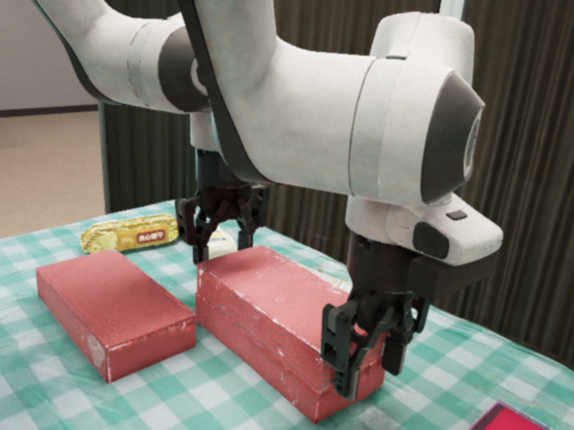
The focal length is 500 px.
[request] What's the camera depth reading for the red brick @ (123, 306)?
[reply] 61.6 cm
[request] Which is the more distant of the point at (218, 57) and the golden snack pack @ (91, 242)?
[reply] the golden snack pack @ (91, 242)
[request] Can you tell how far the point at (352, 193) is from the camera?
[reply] 33.8 cm
